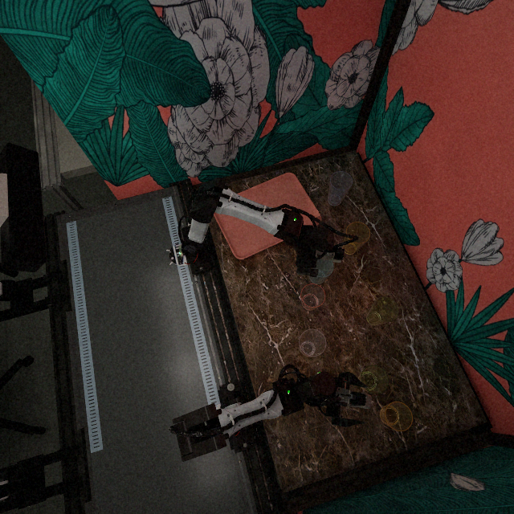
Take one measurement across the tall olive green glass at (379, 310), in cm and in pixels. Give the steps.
True size ≈ 8.3 cm
Edges: (371, 306), (394, 319)
Size in the image = sqrt((394 - 371)^2 + (319 - 306)^2) = 26 px
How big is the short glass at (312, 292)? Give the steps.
True size ≈ 9.1 cm
Edges: (312, 283), (312, 309)
Size in the image = 309 - 283 = 26 px
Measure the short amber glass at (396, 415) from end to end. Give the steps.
True size ≈ 8.9 cm
Edges: (390, 428), (402, 403)
Size in the image = sqrt((402 - 390)^2 + (428 - 403)^2) = 28 px
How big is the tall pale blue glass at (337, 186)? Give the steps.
True size ≈ 14.5 cm
Edges: (329, 203), (345, 171)
Size in the image = sqrt((345 - 329)^2 + (203 - 171)^2) = 36 px
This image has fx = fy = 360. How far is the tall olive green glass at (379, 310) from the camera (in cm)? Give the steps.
Distance from the camera = focal length * true size / size in the image = 360 * 8.3 / 26 = 114.9 cm
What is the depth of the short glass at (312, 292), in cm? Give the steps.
Distance from the camera = focal length * true size / size in the image = 360 * 9.1 / 26 = 126.0 cm
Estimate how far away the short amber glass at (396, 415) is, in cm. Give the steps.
Distance from the camera = focal length * true size / size in the image = 360 * 8.9 / 28 = 114.4 cm
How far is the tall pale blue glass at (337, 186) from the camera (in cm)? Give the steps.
Distance from the camera = focal length * true size / size in the image = 360 * 14.5 / 36 = 145.0 cm
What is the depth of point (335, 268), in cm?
136.0
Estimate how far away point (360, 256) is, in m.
1.377
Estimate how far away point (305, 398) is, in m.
0.909
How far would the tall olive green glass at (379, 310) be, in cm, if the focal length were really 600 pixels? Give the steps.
Distance from the camera = focal length * true size / size in the image = 600 * 8.3 / 26 = 191.5 cm
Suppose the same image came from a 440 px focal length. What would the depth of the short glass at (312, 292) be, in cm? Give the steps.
Distance from the camera = focal length * true size / size in the image = 440 * 9.1 / 26 = 154.0 cm
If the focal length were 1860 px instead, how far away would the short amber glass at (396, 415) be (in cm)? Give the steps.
Distance from the camera = focal length * true size / size in the image = 1860 * 8.9 / 28 = 591.2 cm
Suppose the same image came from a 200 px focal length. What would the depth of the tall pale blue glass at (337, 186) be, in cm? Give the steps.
Distance from the camera = focal length * true size / size in the image = 200 * 14.5 / 36 = 80.6 cm
